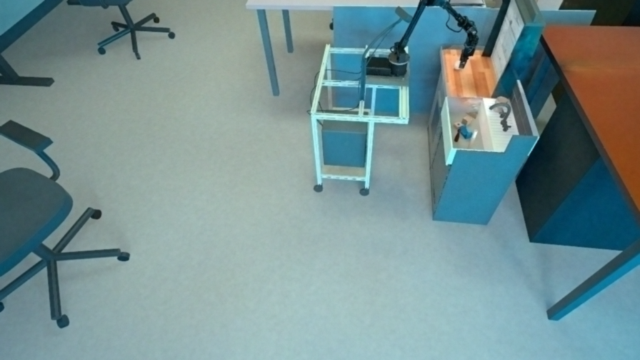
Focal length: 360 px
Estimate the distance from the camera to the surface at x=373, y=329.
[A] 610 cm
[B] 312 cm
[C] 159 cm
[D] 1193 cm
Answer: [C]
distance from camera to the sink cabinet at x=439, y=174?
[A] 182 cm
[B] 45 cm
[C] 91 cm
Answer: [A]
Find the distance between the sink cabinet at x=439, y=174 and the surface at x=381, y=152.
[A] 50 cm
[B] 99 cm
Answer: [A]
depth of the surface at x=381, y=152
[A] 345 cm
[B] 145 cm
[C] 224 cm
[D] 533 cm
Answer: [C]
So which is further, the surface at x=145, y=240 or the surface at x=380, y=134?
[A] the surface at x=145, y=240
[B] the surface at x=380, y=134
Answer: [B]
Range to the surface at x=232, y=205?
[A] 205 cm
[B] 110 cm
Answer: [A]
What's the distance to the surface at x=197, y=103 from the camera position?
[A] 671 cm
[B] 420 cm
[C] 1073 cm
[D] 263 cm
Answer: [D]
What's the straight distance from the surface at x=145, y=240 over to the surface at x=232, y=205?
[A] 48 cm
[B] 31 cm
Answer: [A]
